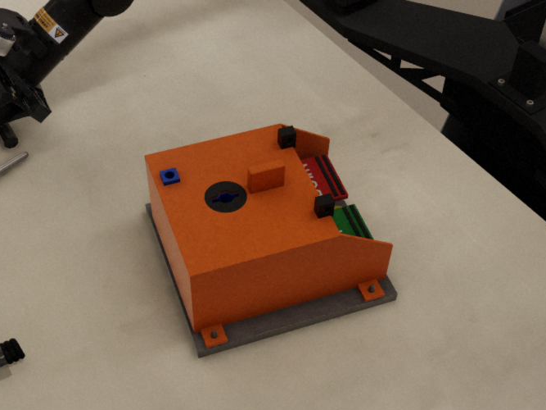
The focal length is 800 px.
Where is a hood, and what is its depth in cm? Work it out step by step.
Location: (280, 201)
Opposite edges: (243, 132), (294, 304)
Span in pixels = √((294 − 243)² + (304 − 132)²) = 179 px
True span ≈ 18.8 cm
Distance = focal length × true span ÷ span in pixels = 800 × 18.8 ÷ 179 = 84.0 cm
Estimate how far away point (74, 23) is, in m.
0.92
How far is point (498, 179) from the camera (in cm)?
127.4
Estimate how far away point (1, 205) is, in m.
0.92
